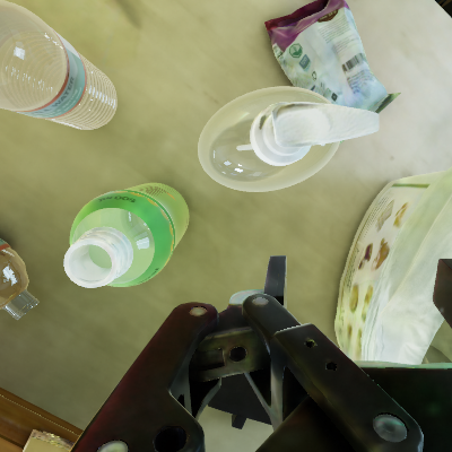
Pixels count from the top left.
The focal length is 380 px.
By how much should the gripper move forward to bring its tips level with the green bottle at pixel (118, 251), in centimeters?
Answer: Close to 3.2 cm.
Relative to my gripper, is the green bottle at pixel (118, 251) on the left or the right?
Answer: Left, judging by the image.
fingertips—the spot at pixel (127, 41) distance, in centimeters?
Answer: approx 34.1 cm
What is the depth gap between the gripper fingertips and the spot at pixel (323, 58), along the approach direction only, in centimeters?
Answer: 22.5 cm in the pointing direction.
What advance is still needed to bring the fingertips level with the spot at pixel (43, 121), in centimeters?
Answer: 22.4 cm in the pointing direction.
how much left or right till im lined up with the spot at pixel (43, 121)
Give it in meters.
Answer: Close to 0.272 m left.
